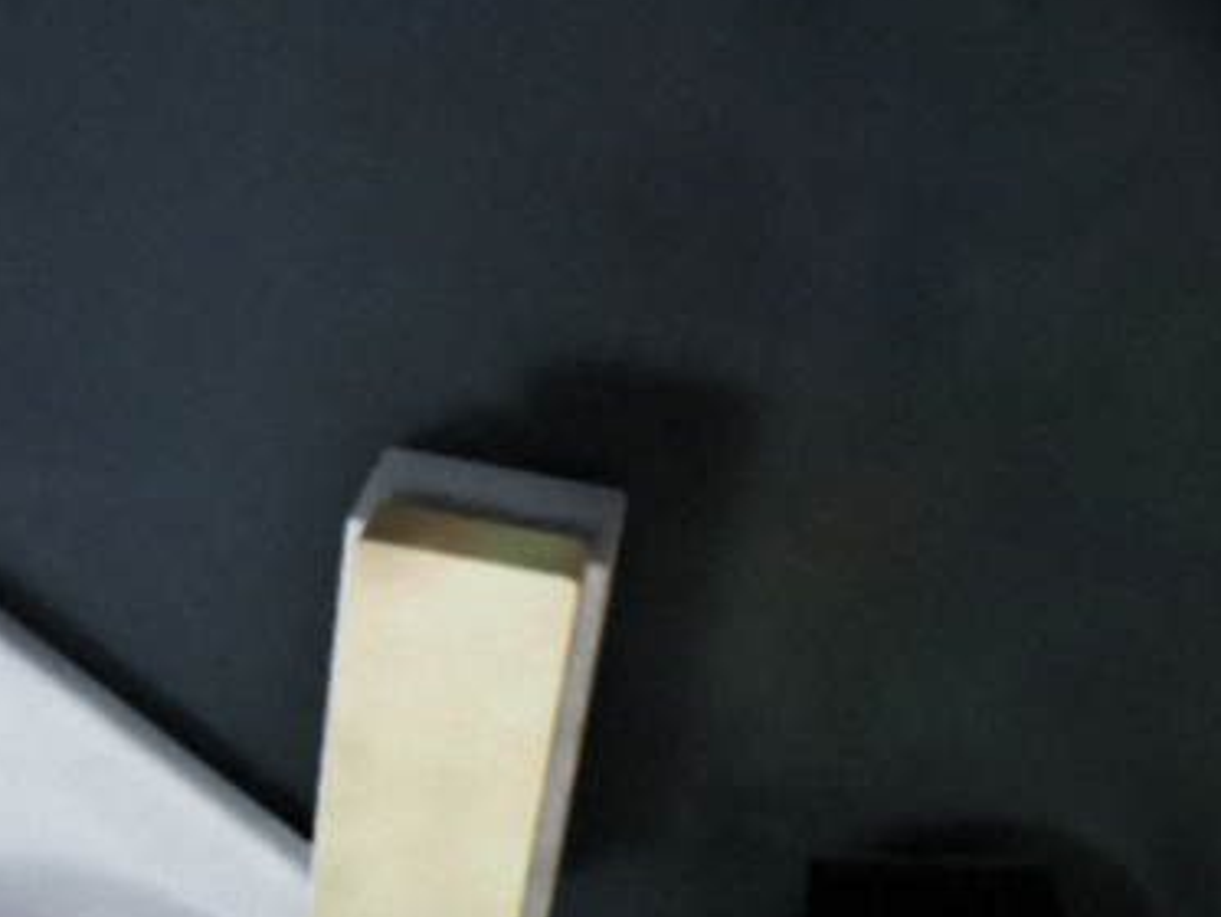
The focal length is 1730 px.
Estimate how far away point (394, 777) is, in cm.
21.6
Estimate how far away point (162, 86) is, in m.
0.210
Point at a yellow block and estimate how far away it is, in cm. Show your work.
Pixel: (459, 853)
Edges: (324, 727), (575, 774)
Span in pixels = √((575 - 324)² + (774 - 727)²) = 255 px
True span ≈ 3.3 cm
Depth = focal length × true span / span in pixels = 1730 × 3.3 / 255 = 22.4 cm
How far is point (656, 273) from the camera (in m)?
0.222
